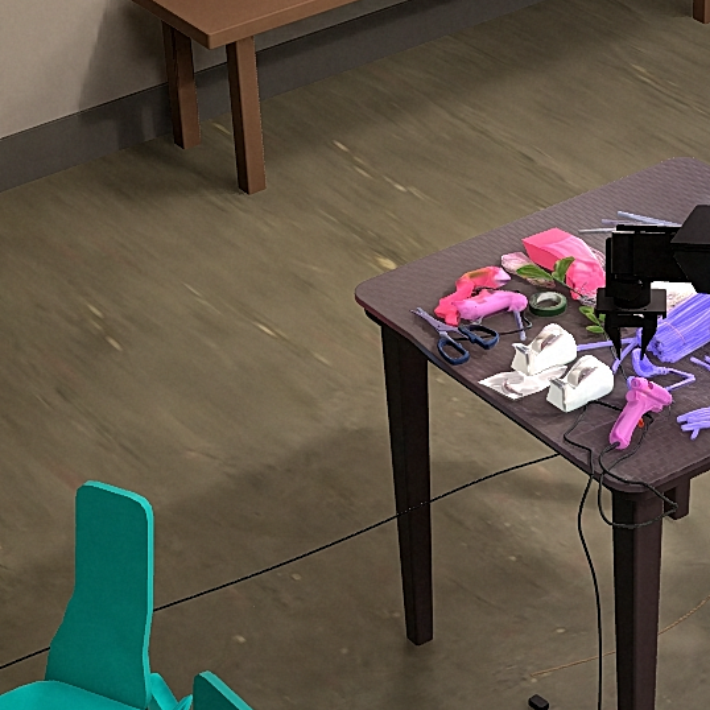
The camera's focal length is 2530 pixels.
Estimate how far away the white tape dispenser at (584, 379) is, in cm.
381.3
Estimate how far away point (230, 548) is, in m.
4.696
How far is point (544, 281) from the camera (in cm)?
406.2
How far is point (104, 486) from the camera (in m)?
3.532
